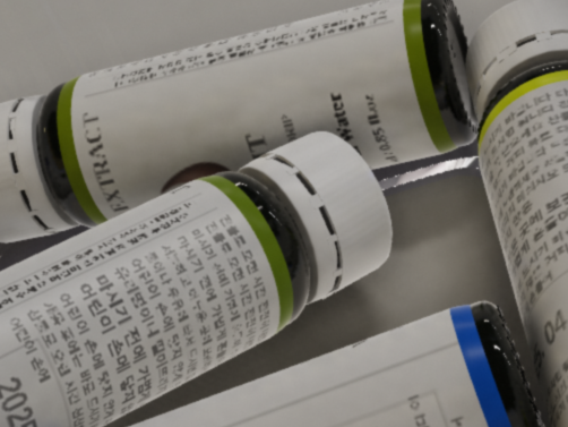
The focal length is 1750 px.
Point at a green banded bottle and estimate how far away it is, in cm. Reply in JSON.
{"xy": [175, 283], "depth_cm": 22.1}
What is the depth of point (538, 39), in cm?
23.7
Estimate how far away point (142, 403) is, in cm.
22.6
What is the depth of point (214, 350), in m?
0.227
